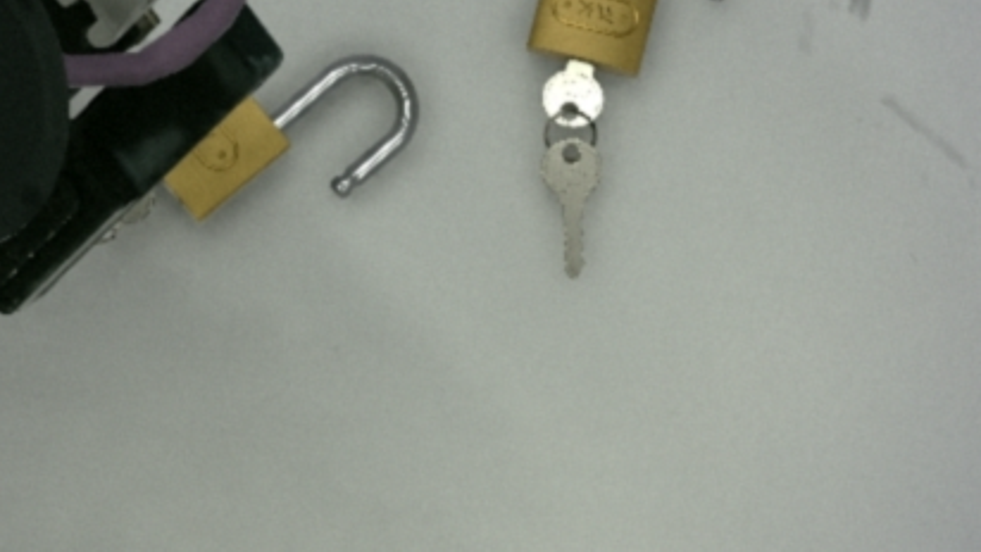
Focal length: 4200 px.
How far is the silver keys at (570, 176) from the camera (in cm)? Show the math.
Physical size ~ 5.5 cm
Edge pixels: (568, 273), (574, 59)
Size in pixels = sqrt((574 - 568)**2 + (273 - 59)**2) = 214 px
Depth = focal length * physical size / size in pixels = 4200 * 5.5 / 214 = 107.9 cm
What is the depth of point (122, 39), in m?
0.85
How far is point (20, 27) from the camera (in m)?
0.77
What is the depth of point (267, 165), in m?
1.08
